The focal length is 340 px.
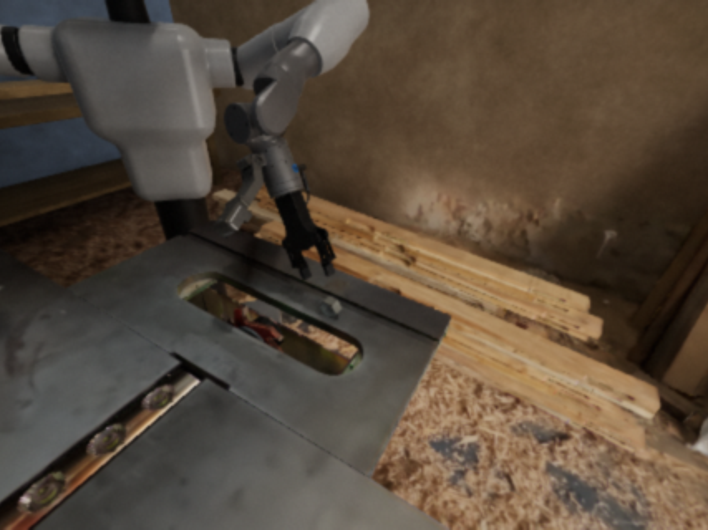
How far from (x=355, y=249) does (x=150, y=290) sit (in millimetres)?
1499

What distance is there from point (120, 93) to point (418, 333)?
781mm

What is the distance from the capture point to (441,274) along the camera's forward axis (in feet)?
6.00

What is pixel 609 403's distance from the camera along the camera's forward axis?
1.32 m

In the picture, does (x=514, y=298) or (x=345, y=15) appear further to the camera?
(x=514, y=298)

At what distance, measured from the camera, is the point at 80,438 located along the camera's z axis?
45.0 cm

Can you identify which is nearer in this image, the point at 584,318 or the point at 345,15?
the point at 345,15

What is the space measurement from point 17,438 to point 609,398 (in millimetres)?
1738

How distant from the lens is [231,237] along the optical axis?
0.83m

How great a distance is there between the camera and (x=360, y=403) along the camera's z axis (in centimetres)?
49.1

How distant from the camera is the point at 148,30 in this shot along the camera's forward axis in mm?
724

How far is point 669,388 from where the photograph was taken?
5.090 ft

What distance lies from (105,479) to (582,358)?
1.64m

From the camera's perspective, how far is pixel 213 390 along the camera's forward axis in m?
0.51

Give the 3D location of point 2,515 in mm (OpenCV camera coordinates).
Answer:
(-362, 261, 388)

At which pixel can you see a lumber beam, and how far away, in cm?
[702, 322], 145.8 cm

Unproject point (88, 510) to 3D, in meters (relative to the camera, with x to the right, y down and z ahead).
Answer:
(-0.277, 0.260, 0.387)

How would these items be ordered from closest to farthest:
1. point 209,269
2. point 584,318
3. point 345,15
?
point 345,15 < point 209,269 < point 584,318

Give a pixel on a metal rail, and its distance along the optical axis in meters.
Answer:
(174, 390), 0.508 meters

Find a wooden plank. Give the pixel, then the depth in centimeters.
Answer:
(644, 396), 127.0 centimeters
